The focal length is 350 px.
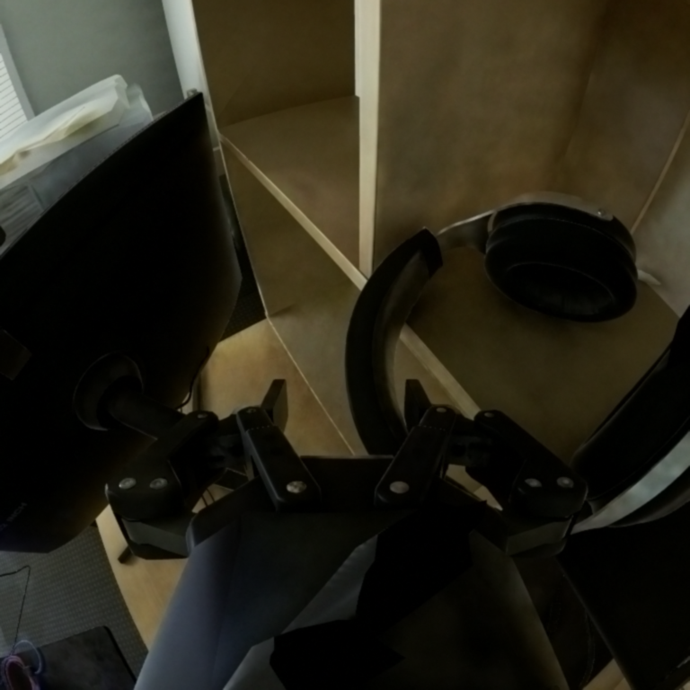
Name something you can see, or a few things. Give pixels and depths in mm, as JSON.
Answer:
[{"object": "black headset", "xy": [545, 239], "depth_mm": 161}]

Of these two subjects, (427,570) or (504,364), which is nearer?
(427,570)

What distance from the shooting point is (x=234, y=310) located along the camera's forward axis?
186.1 cm

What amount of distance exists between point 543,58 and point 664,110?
114 millimetres

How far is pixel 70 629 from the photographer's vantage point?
0.894m

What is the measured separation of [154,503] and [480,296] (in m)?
0.238

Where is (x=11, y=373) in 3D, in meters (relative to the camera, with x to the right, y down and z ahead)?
(-0.317, 0.027, 0.230)

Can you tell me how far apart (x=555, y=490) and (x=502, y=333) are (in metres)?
0.163

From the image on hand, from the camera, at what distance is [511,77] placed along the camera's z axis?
6.46 inches

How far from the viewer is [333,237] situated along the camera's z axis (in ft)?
0.931

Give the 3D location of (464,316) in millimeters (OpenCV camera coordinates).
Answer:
(83, -20, 236)

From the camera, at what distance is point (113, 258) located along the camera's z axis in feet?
1.049

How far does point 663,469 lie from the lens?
82 mm

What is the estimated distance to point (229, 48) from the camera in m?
0.357

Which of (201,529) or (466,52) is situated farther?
(466,52)

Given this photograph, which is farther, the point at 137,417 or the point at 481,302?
the point at 137,417

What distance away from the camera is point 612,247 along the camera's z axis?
14.8 cm

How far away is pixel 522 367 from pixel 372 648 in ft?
0.759
